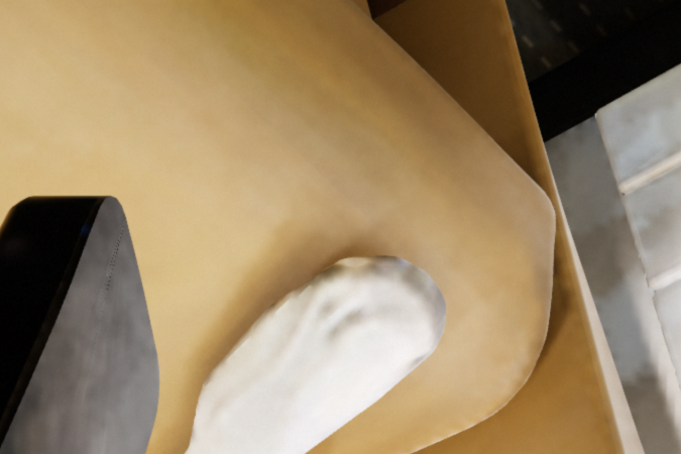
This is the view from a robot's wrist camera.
Input: What distance along the pointing axis separates the jaws from the long white sock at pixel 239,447?
(A) 22 cm
(B) 36 cm
(C) 59 cm
(D) 13 cm
Output: A
Input: Does the TCP fall short of the spot at pixel 2,190 after 40 cm along its heading?
(A) Yes
(B) No
Output: B
Input: How far in the gripper's pointing direction does the spot at pixel 245,84 lie beyond the fingertips?
(A) 26 cm
(B) 13 cm
Output: A
Input: Does the long white sock appear on the left or right relative to the tool tip?
(A) left
(B) right
Output: A
Input: how much left or right till im lined up with the spot at pixel 245,84
(A) 8 cm to the left
(B) 8 cm to the right
Output: A
